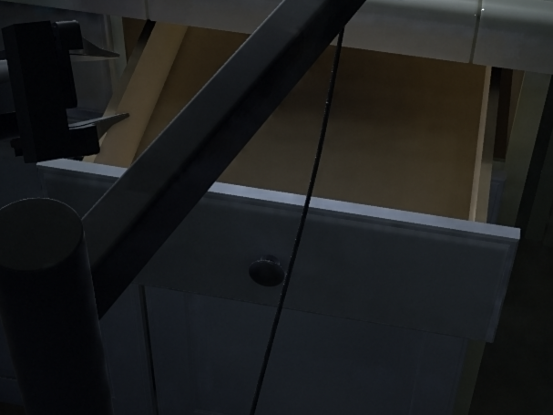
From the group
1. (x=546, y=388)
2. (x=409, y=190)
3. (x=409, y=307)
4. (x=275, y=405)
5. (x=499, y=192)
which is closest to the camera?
(x=409, y=307)

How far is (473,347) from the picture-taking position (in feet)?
4.61

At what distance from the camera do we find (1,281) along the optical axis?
0.42 m

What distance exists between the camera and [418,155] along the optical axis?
1.15 metres

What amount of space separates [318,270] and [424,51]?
236 mm

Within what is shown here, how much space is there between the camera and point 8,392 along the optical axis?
5.473 feet

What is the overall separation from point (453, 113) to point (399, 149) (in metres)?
0.08

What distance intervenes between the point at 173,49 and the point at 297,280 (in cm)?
36.2

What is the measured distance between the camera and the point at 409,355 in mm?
1418

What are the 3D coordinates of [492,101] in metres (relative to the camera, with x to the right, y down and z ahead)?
(0.206, -0.101, 1.073)

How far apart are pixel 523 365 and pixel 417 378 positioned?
507mm

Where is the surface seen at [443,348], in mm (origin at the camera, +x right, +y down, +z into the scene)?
(206, 175, 1391)

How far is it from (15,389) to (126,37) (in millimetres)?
702

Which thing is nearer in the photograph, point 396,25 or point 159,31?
point 396,25

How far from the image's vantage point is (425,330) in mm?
1022

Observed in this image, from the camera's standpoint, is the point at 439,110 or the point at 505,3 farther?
the point at 439,110

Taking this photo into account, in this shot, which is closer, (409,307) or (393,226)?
(393,226)

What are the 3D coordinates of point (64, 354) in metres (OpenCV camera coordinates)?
(-0.084, 0.058, 0.448)

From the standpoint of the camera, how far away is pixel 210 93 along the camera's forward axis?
20.92 inches

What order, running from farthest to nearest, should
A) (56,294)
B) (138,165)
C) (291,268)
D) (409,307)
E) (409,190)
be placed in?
(409,190)
(409,307)
(291,268)
(138,165)
(56,294)

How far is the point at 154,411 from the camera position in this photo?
1.65m

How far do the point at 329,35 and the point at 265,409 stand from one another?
1.03 meters

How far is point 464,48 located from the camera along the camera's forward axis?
41.14 inches
